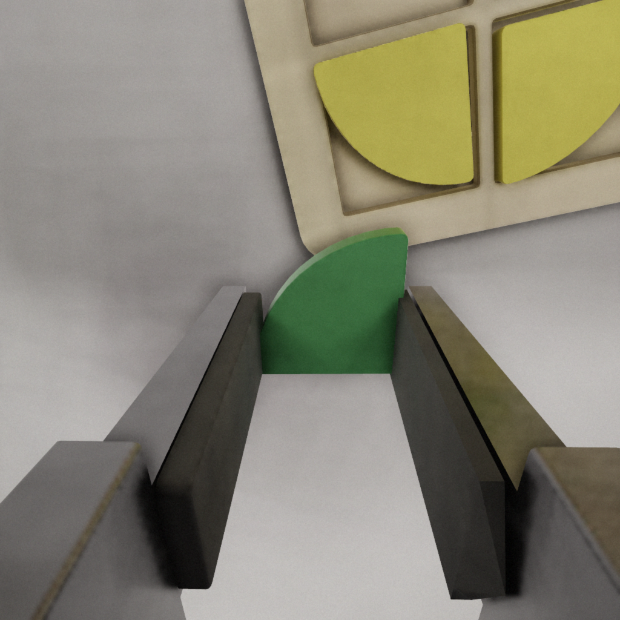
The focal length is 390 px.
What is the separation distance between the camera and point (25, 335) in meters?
0.100

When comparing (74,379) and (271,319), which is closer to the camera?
(271,319)

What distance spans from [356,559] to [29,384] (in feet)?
0.393

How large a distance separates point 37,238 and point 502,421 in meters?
0.099

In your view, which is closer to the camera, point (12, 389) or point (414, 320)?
point (414, 320)

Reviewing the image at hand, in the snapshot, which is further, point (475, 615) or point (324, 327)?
point (475, 615)

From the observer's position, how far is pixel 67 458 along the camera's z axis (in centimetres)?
2.8

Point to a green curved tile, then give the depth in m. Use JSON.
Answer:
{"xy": [322, 296], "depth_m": 0.065}

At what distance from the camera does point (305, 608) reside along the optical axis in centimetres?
15.4

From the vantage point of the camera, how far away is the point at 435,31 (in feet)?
0.211

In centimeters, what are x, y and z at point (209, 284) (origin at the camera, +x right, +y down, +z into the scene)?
(-2.4, -0.6, 9.4)

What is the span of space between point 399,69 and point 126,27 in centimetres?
5.0

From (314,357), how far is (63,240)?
2.54 inches

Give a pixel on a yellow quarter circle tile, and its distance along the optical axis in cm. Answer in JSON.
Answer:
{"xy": [384, 84], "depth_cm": 6.8}

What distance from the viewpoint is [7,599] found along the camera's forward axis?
0.020 meters

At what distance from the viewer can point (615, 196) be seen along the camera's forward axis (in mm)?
77

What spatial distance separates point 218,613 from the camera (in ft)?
0.513

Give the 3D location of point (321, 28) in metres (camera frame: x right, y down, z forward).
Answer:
(0.002, -0.048, 0.068)

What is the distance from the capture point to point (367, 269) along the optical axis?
6.3 centimetres
